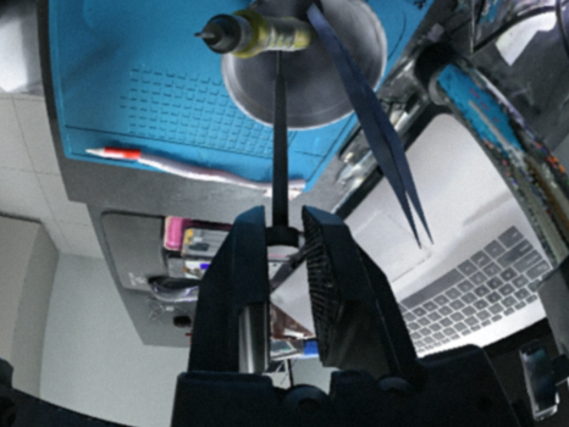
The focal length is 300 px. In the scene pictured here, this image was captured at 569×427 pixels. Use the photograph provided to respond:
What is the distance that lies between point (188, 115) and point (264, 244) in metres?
0.167

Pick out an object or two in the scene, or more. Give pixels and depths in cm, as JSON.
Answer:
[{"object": "tweezers", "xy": [384, 138], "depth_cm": 10.7}, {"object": "upright pole", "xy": [553, 210], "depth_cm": 10.2}, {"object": "toothbrush", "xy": [125, 151], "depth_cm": 20.8}, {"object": "yellow black screwdriver", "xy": [220, 32], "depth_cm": 5.9}]

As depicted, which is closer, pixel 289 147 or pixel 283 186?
pixel 283 186

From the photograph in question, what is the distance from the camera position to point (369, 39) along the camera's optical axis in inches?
4.38

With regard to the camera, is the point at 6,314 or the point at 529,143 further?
the point at 6,314

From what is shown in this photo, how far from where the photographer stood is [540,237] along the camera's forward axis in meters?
0.112

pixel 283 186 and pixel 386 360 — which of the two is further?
pixel 283 186

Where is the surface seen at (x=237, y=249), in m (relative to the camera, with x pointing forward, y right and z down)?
(0.067, -0.010, 0.008)

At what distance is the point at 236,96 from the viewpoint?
11.8cm

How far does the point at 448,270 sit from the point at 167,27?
0.331 m

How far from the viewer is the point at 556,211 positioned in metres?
0.100

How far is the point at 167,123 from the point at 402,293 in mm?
313

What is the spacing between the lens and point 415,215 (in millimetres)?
273

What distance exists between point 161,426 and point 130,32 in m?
1.988

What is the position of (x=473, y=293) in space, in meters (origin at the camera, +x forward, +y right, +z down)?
(0.284, 0.211, 0.094)

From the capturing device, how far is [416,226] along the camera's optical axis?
279 mm

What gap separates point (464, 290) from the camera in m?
0.287

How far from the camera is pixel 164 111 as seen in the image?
19.5 cm
